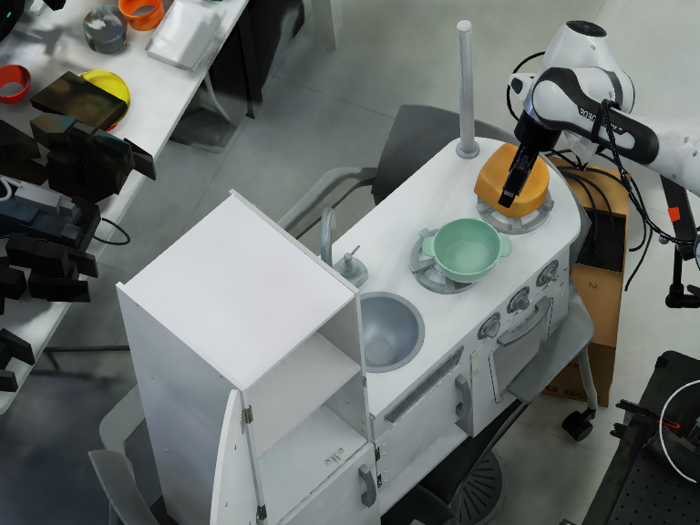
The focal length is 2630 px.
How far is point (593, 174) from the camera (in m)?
5.416
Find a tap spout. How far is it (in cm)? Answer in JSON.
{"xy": [325, 216], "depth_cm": 448.0}
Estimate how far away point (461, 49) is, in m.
4.482
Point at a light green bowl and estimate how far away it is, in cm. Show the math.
Position in the image: (478, 241)
Edge pixels: (441, 271), (490, 224)
Size in the image = √((490 - 441)² + (271 - 224)²) = 68 px
True size ≈ 12.1 cm
Depth = focal length · true size / size in the image = 2630 · 12.1 / 68 = 468.0 cm
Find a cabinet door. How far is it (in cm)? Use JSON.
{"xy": [398, 445], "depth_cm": 460.9}
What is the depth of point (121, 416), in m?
4.729
